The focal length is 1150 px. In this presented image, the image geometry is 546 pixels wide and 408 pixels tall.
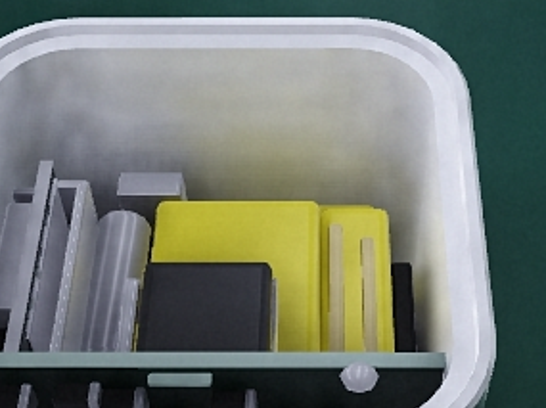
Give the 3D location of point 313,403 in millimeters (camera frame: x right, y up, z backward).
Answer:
(3, -13, -73)

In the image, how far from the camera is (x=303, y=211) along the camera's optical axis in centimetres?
8.6

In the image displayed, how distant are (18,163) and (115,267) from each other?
0.48 inches

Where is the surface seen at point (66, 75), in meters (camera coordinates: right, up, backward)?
(-0.015, 0.009, -0.086)

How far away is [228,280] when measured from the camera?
7.6 cm

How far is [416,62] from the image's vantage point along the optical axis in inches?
3.24

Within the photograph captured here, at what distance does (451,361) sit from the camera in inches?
2.67

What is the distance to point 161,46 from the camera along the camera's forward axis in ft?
0.276

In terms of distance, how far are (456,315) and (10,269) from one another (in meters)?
0.031

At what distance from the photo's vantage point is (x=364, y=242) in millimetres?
84

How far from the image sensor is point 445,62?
81 millimetres

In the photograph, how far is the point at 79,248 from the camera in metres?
0.080

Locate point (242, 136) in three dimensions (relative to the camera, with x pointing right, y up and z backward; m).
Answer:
(-0.002, 0.005, -0.091)

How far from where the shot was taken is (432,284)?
8.0 centimetres
